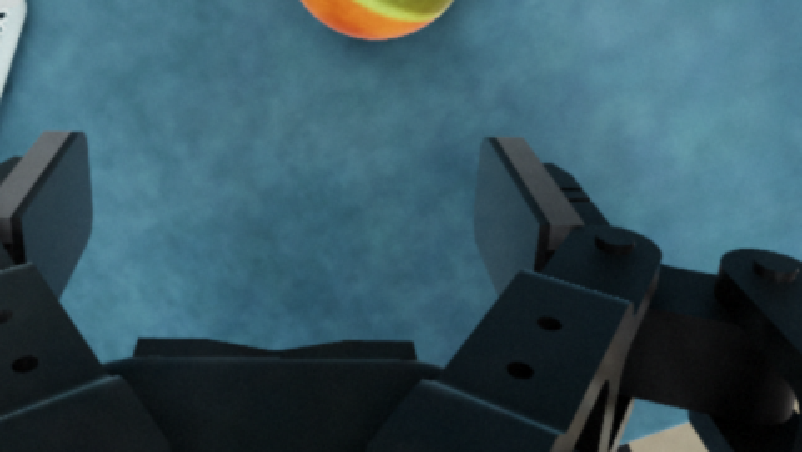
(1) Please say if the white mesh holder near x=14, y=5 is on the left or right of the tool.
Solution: Left.
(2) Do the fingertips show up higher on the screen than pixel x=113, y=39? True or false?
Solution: False.
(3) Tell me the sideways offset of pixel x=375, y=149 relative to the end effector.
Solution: Right by 1.1 inches.
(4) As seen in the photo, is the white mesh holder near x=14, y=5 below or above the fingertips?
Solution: Above.
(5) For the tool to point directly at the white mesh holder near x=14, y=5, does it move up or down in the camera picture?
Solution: Up.
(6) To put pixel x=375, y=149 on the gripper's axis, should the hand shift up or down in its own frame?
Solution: Down.
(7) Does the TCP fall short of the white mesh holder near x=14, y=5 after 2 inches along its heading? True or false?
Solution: True.
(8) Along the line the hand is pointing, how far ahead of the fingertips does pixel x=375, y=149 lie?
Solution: About 3.7 inches.
